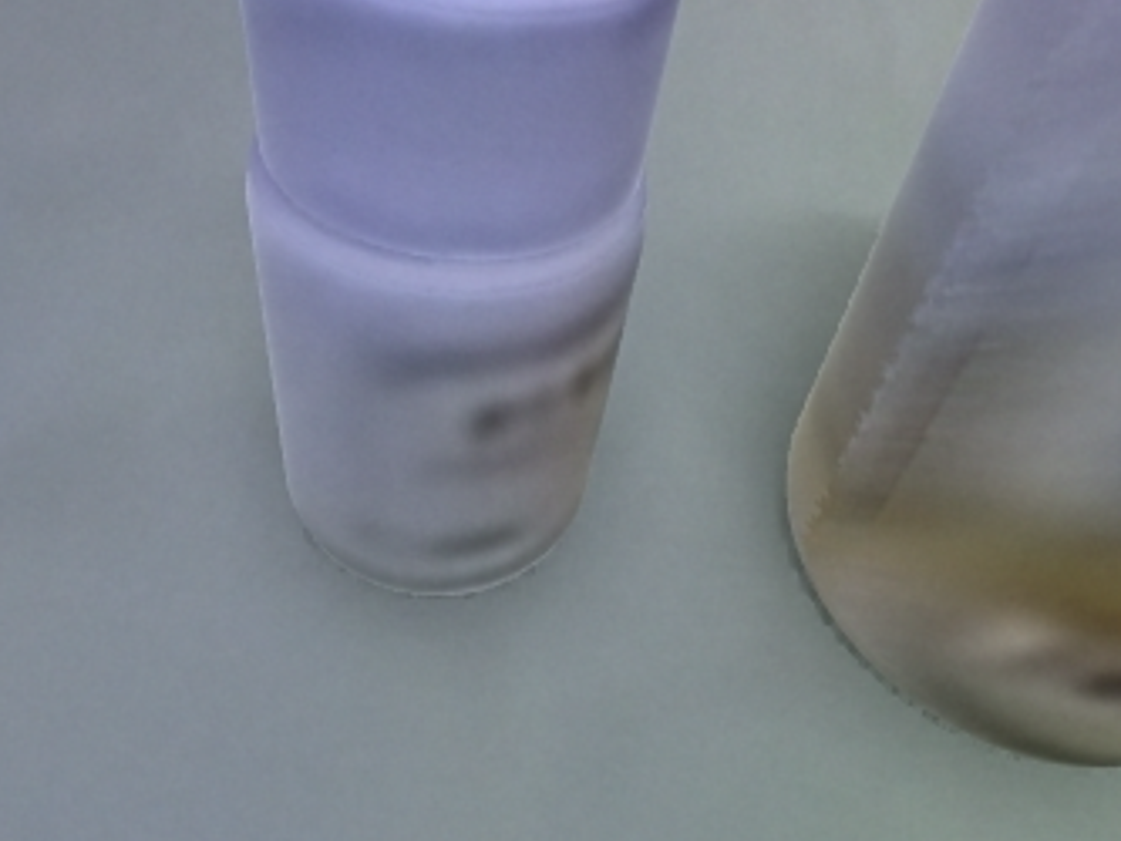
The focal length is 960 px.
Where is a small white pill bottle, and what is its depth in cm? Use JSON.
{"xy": [449, 388], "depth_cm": 7.1}
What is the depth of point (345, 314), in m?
0.067
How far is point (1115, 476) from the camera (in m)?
0.067
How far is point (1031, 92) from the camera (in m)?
0.064
